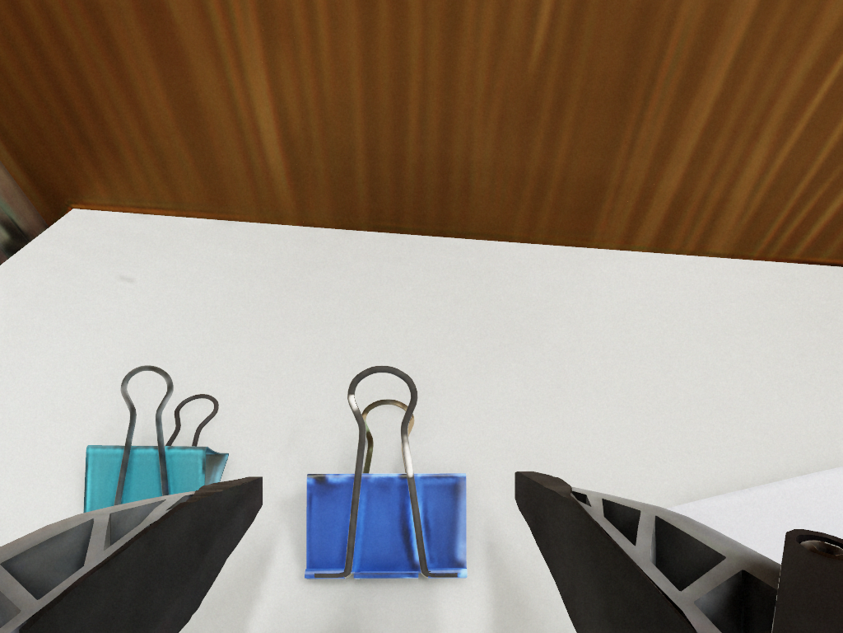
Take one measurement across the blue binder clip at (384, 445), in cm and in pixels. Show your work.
Real size ≈ 6.8 cm
Edges: (384, 366), (386, 578)
Size in the image = √((386 - 384)² + (578 - 366)²) = 212 px
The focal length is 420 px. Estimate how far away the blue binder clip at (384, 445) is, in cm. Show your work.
Depth = focal length · real size / size in the image = 420 · 6.8 / 212 = 13.5 cm
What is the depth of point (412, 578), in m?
0.137
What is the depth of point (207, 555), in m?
0.089
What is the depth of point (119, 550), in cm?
6.5
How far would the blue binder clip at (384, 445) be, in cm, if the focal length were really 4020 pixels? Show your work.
Depth = focal length · real size / size in the image = 4020 · 6.8 / 212 = 128.9 cm
